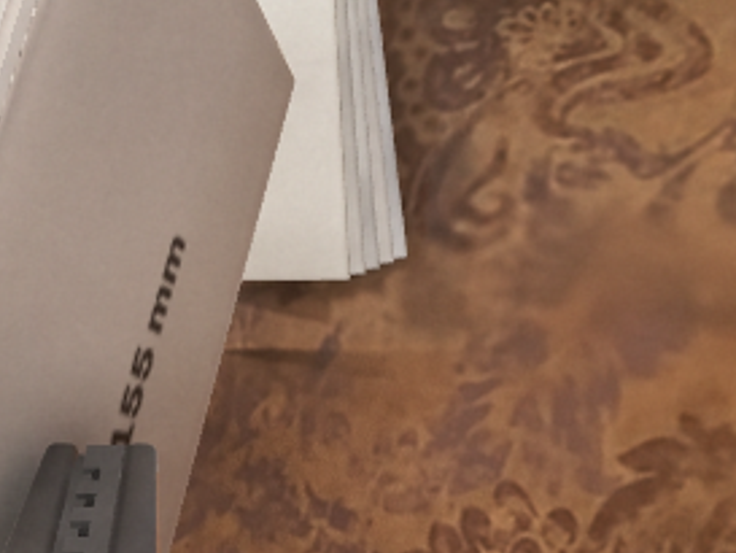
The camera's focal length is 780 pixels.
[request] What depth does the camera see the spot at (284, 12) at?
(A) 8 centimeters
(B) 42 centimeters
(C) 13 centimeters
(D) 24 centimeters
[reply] D
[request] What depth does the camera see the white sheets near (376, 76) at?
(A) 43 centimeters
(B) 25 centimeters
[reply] B
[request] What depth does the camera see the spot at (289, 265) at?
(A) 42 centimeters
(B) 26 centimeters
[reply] B
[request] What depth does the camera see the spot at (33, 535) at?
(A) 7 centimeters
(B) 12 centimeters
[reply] A
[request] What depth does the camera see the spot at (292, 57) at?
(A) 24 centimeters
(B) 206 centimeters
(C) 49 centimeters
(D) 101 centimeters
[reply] A
